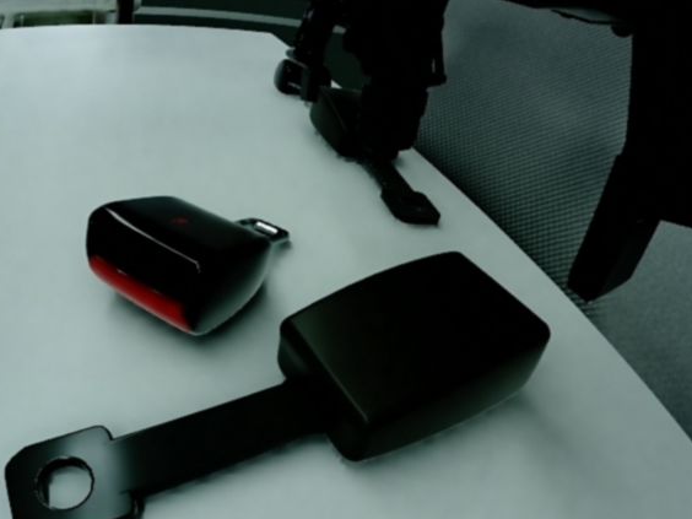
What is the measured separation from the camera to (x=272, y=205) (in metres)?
0.239

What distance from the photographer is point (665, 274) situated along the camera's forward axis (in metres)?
0.222

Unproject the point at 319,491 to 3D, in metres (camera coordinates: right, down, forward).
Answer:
(-0.007, 0.059, 0.113)

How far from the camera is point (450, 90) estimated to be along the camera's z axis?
41.7 cm

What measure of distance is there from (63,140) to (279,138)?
146mm

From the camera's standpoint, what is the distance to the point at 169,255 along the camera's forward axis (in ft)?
0.421

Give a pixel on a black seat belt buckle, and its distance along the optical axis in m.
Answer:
(342, 351), 0.124 m

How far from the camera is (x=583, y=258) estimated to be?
0.089m

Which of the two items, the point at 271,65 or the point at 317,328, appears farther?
the point at 271,65

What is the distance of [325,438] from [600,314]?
0.196 m

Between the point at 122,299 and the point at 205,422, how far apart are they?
66 mm

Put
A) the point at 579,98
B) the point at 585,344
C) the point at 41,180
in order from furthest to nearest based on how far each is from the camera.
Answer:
1. the point at 579,98
2. the point at 41,180
3. the point at 585,344

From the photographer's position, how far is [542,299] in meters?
0.219

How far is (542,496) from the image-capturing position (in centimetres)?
12.3

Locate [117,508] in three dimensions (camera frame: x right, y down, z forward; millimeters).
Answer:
(-52, 55, 90)

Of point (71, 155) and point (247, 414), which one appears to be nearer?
point (247, 414)

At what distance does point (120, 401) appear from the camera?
12.2 centimetres

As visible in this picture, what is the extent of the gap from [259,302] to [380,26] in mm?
103
